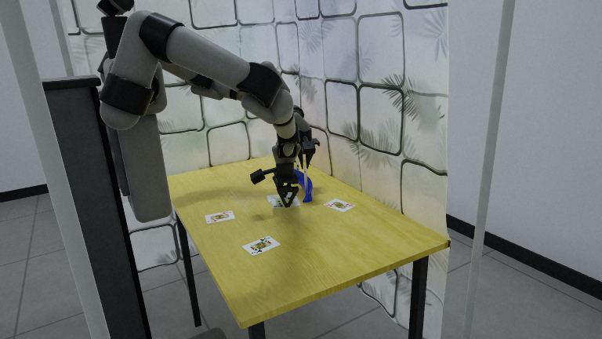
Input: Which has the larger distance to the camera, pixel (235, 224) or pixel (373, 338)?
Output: My answer is pixel (373, 338).
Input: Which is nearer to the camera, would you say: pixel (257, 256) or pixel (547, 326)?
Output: I'd say pixel (257, 256).
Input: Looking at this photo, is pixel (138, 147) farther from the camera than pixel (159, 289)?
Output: No
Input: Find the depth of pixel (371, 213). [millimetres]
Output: It's 1196 millimetres away.
